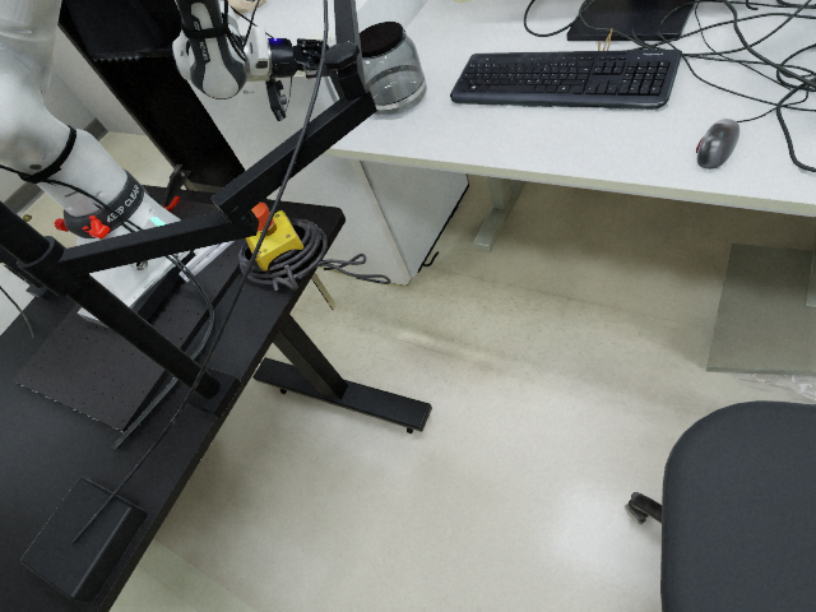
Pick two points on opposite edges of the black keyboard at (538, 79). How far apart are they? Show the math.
Actual size ≈ 44.4 cm
Opposite edges: (458, 79), (674, 79)
Apparent size = 674 - 458 = 216 px
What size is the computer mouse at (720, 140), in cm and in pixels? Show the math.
Actual size ≈ 9.9 cm
Opposite edges: (700, 166), (736, 121)
Apparent size = √((736 - 700)² + (166 - 121)²) = 58 px
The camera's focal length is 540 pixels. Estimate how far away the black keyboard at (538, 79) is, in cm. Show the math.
Depth = focal length · actual size / apparent size = 540 · 44.4 / 216 = 111.0 cm
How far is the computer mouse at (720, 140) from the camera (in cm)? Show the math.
Depth = focal length · actual size / apparent size = 540 · 9.9 / 58 = 92.2 cm
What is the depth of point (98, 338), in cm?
95.3
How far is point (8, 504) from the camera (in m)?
0.812
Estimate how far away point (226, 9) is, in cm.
87.7
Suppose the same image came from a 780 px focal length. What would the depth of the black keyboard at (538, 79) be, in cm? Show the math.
Depth = focal length · actual size / apparent size = 780 · 44.4 / 216 = 160.3 cm
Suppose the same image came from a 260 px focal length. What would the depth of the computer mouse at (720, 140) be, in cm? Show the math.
Depth = focal length · actual size / apparent size = 260 · 9.9 / 58 = 44.4 cm
